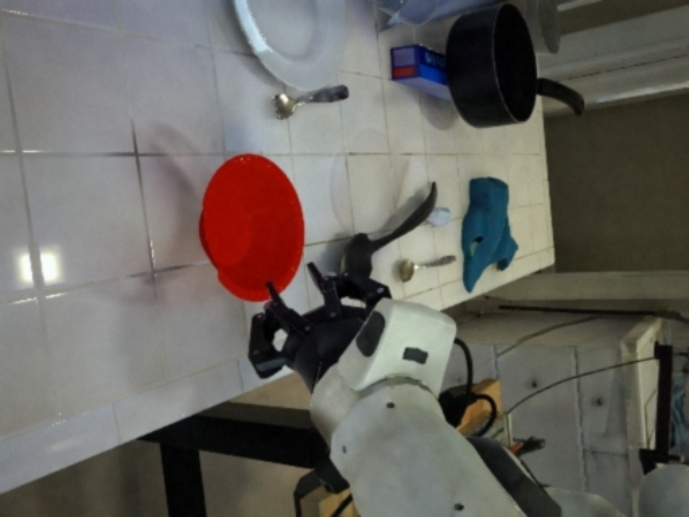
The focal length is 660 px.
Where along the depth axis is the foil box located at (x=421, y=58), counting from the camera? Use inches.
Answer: approximately 37.7 in
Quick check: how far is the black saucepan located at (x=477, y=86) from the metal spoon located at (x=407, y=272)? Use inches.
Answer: approximately 11.7 in
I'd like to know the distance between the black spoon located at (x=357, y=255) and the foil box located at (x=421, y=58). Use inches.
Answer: approximately 12.3 in
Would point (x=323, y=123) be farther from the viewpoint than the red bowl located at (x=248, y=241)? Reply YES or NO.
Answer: YES
